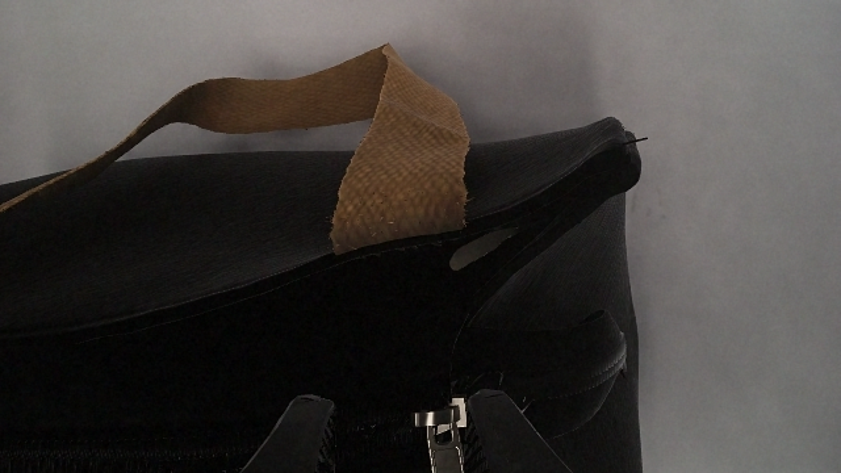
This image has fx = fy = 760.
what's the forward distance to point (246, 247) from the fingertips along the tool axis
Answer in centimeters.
7.9
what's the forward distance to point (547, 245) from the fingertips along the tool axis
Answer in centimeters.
3.7
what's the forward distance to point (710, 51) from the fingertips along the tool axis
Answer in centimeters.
22.5
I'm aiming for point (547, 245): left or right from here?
right
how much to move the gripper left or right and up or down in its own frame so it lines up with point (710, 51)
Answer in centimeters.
13.6 right, 3.4 up
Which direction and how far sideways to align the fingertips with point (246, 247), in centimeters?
3.7 left
